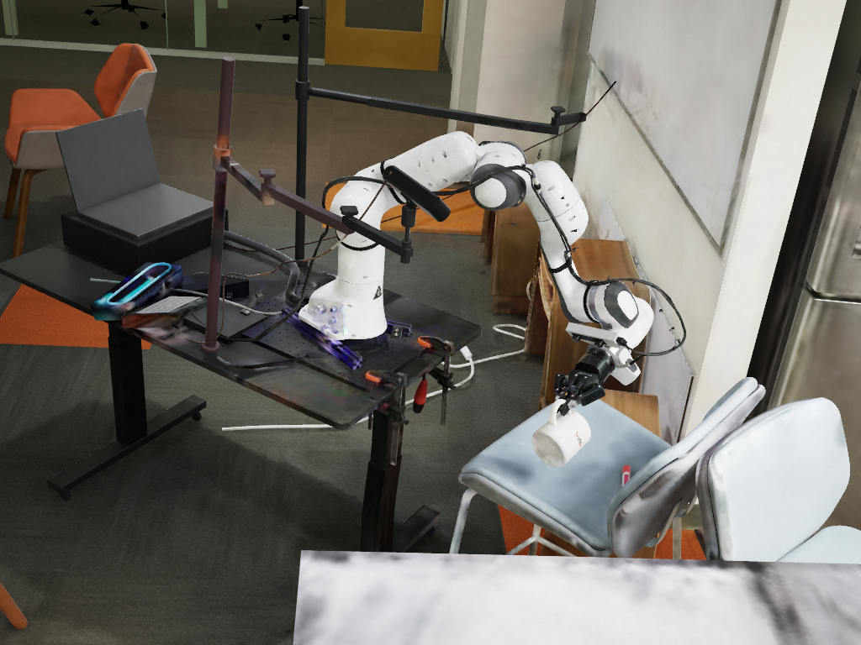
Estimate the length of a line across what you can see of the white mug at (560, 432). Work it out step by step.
Real size ≈ 13.2 cm
Endpoints: (538, 455), (579, 413)
Size in pixels = √((579 - 538)² + (455 - 413)²) = 59 px
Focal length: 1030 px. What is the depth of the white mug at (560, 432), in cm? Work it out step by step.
Depth = focal length × real size / size in pixels = 1030 × 13.2 / 59 = 230.4 cm
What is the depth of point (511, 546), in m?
3.078
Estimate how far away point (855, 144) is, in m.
2.563
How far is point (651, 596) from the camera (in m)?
1.548
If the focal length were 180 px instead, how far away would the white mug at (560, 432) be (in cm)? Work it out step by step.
Depth = focal length × real size / size in pixels = 180 × 13.2 / 59 = 40.3 cm
